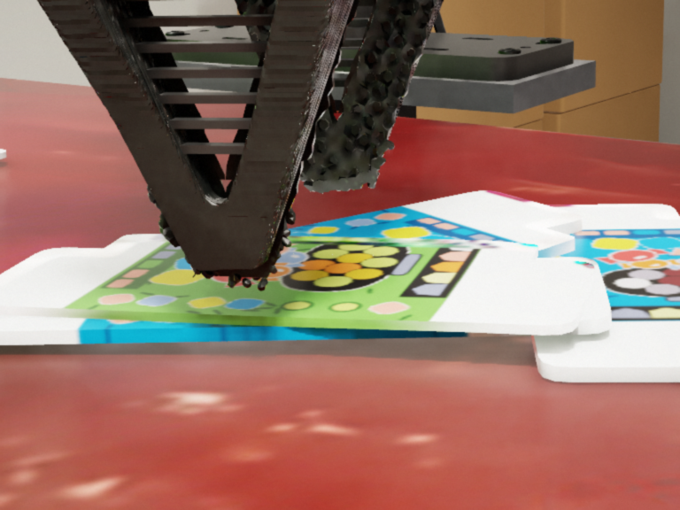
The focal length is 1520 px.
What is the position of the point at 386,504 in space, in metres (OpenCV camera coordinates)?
(0.007, 0.039, 0.236)

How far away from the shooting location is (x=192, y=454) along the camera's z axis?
25.8cm

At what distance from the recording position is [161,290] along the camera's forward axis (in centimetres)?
32.5

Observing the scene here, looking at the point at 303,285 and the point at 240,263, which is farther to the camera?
the point at 303,285

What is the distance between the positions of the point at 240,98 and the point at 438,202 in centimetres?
14.2

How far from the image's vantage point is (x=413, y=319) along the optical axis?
29.8 centimetres

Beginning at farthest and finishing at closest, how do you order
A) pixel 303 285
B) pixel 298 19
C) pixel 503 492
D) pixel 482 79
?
pixel 482 79 > pixel 303 285 > pixel 298 19 > pixel 503 492

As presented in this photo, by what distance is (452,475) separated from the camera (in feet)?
0.810

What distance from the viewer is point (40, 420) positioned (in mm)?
276

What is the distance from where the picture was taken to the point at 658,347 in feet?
0.971

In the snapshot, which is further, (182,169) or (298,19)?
(182,169)

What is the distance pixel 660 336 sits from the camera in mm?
302

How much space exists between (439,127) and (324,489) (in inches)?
12.94

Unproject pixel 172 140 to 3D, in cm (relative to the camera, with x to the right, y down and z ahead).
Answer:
(-3.1, -2.1, 28.1)

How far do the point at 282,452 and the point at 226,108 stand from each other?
0.370m

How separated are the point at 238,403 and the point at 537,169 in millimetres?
222

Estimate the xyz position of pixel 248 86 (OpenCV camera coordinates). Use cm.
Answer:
(-4.2, -7.8, 70.2)

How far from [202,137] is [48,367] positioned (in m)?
0.058

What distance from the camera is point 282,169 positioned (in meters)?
0.277

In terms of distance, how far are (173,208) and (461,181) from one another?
193mm

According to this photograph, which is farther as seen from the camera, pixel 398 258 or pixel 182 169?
pixel 398 258

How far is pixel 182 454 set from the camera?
258 mm

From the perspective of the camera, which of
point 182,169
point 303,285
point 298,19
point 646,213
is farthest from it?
point 646,213
